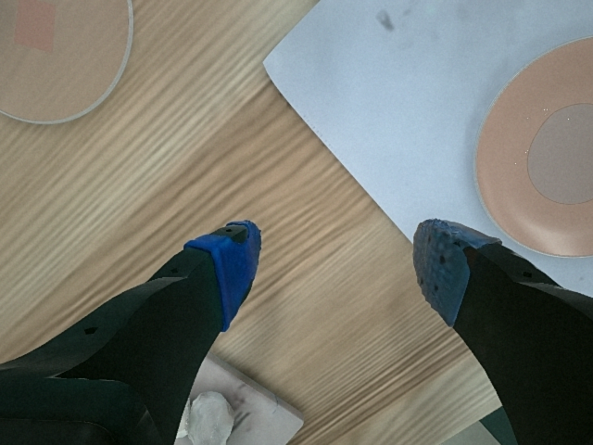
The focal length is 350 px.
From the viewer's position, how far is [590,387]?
0.06 metres

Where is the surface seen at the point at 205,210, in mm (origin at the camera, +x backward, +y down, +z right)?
(-172, -6, -45)

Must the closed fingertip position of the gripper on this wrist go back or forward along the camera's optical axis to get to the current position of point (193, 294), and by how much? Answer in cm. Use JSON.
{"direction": "back", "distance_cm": 3.8}

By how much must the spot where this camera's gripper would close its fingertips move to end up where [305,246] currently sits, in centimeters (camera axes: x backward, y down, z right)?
(-4.8, 1.1, -0.9)

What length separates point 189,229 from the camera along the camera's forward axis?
175 millimetres

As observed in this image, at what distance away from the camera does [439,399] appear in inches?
7.31

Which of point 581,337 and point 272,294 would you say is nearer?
point 581,337

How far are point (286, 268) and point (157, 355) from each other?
0.10 m

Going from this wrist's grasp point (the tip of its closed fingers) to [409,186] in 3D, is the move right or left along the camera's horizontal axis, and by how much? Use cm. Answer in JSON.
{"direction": "right", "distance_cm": 3.8}

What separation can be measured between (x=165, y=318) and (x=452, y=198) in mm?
135

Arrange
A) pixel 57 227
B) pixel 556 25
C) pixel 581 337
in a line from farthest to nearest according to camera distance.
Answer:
pixel 57 227
pixel 556 25
pixel 581 337

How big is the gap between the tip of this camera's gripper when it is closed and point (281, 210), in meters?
0.05

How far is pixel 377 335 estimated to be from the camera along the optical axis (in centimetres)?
18.0

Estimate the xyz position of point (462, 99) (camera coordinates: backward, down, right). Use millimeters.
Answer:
(-153, -53, 72)

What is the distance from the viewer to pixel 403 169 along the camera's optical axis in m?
0.16

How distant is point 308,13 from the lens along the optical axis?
0.15 meters

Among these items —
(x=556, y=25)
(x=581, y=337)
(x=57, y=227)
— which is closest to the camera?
(x=581, y=337)

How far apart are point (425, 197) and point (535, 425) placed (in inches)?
4.03

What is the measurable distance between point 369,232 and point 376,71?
72 mm

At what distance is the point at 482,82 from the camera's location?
151 millimetres

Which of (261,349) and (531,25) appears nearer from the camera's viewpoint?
(531,25)

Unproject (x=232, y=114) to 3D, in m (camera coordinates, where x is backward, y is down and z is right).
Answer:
(-0.162, -0.050, -0.030)

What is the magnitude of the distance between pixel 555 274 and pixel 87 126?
0.23 metres

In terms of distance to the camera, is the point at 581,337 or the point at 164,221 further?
the point at 164,221

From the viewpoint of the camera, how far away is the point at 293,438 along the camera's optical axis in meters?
0.20

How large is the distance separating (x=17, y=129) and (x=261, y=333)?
159 millimetres

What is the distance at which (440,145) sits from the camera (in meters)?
0.16
